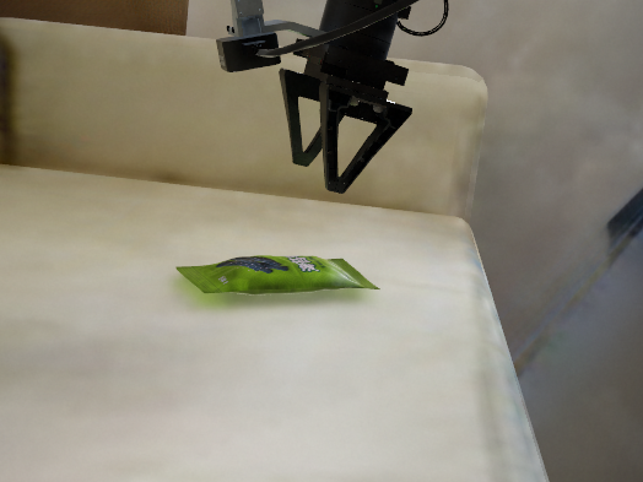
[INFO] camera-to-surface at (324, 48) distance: 22.9 in
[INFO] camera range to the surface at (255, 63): 23.5 in
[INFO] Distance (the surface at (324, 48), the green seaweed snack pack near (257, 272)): 7.0 in
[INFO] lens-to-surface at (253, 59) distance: 23.5 in
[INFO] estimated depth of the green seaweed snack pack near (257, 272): 24.5 in
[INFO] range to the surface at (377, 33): 23.7 in
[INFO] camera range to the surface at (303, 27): 23.2 in
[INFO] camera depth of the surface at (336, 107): 22.4 in
